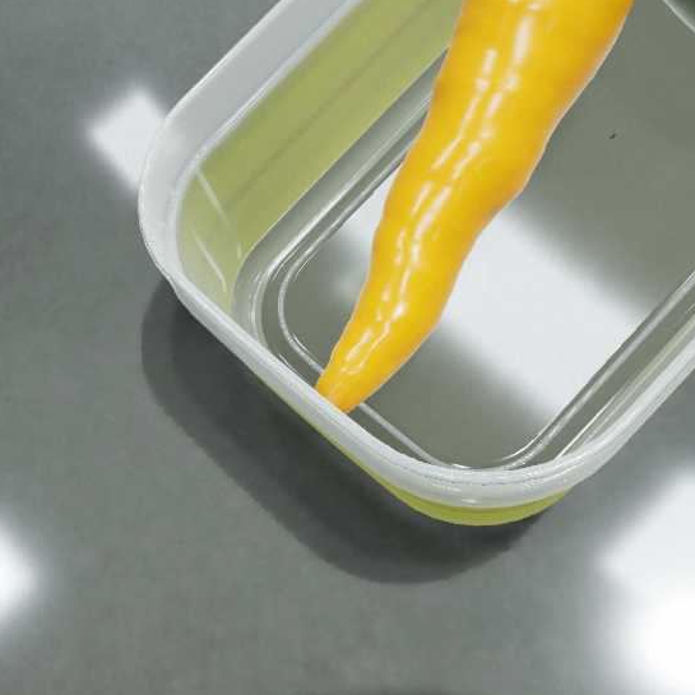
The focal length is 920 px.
(1) What's the z-distance of the orange carrot located at (541, 50) from the camera (inches)? Use a full sentence.
Solution: The orange carrot located at (541, 50) lies at roughly 8.4 inches from the camera.
(2) Are the camera and the spot at (111, 599) separated by more than 6 inches?
Solution: yes
(3) Is the spot at (22, 383) out past 23 inches from the camera?
Solution: no
(4) Give the depth of the spot at (211, 337) relative to the camera. In inches, please. Use a full sentence.
Solution: The spot at (211, 337) is at a depth of 9.7 inches.
(5) Is the spot at (426, 547) less than 21 inches out from the lens?
Solution: yes
(6) Depth estimate for the spot at (661, 449), please. In inches, please. Use a full sentence.
Solution: Relative to the camera, the spot at (661, 449) sits at a depth of 8.8 inches.
